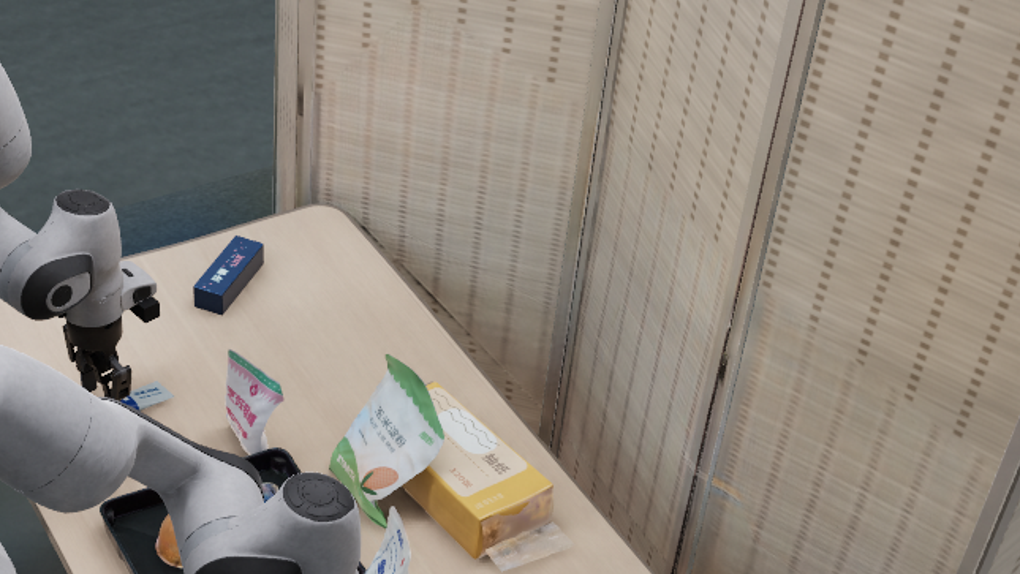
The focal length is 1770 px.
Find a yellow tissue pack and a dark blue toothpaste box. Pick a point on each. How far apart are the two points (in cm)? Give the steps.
Yellow tissue pack: at (502, 503), depth: about 231.4 cm
Dark blue toothpaste box: at (247, 261), depth: about 272.1 cm
Gap across the image: about 51.1 cm
Depth gap = 272.1 - 231.4 = 40.7 cm
Straight-line distance = sqrt(gap across the image^2 + depth gap^2) = sqrt(51.1^2 + 40.7^2) = 65.3 cm
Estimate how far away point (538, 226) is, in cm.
281.6
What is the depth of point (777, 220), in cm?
220.4
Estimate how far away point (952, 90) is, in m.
1.95
